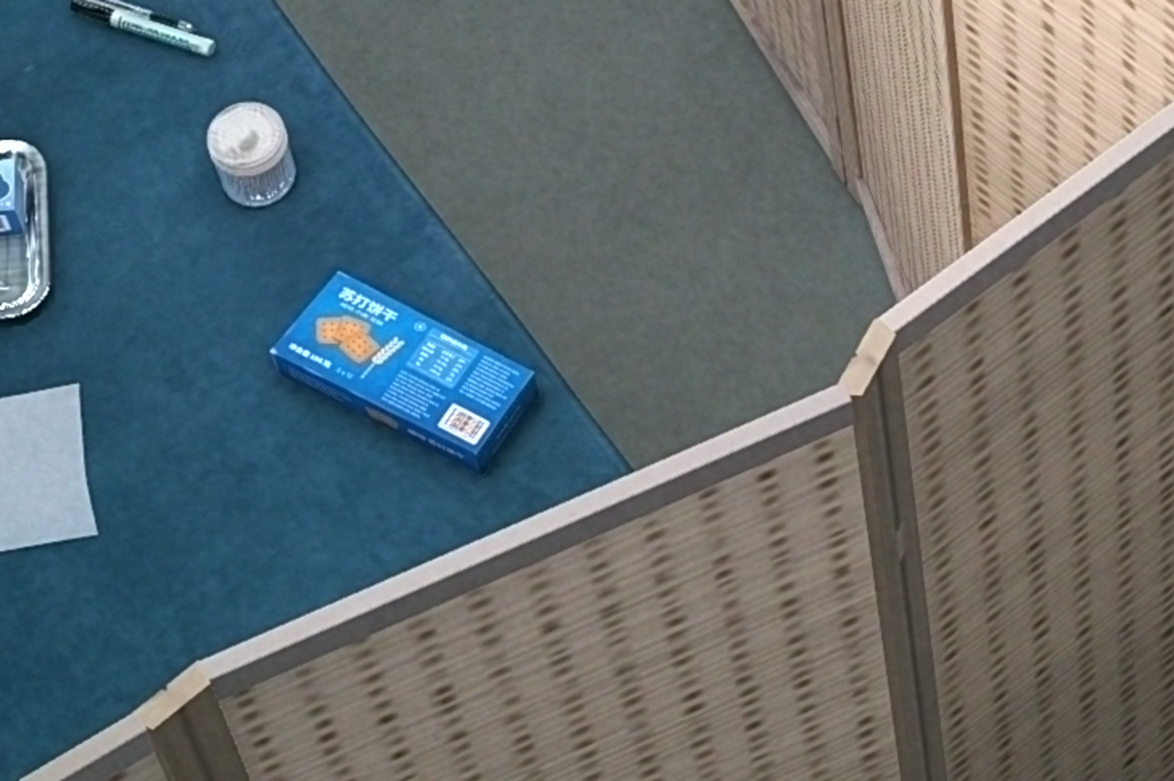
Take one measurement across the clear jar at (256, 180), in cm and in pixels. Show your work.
Real size: about 6.9 cm
Edge pixels: (223, 190), (295, 169)
Size in the image = sqrt((295 - 223)^2 + (190 - 169)^2) = 75 px
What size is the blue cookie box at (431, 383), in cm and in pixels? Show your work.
Real size: about 22.5 cm
Edge pixels: (299, 317), (516, 426)
Size in the image = sqrt((516 - 299)^2 + (426 - 317)^2) = 243 px
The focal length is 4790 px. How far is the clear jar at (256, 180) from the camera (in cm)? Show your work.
Depth = focal length * real size / size in the image = 4790 * 6.9 / 75 = 440.7 cm
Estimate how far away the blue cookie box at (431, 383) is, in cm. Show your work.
Depth = focal length * real size / size in the image = 4790 * 22.5 / 243 = 443.5 cm
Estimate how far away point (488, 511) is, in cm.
423.7
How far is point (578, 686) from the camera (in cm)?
325.4
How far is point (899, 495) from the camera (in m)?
3.27
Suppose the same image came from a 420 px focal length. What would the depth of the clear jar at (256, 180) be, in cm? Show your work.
Depth = focal length * real size / size in the image = 420 * 6.9 / 75 = 38.6 cm
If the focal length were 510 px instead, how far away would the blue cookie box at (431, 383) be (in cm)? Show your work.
Depth = focal length * real size / size in the image = 510 * 22.5 / 243 = 47.2 cm
